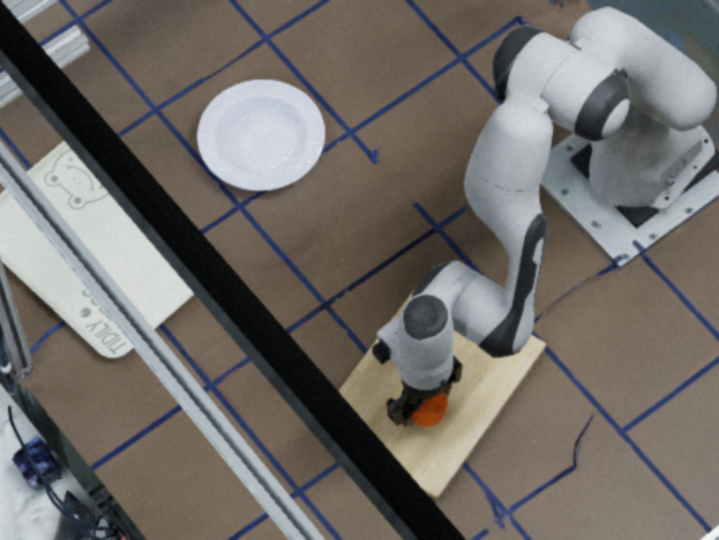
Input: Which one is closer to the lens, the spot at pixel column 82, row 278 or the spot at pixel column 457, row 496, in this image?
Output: The closer one is the spot at pixel column 82, row 278.
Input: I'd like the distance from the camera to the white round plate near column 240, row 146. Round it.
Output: About 4.6 m from the camera.
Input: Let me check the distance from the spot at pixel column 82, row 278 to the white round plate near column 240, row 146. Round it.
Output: Straight line: 1.2 m.
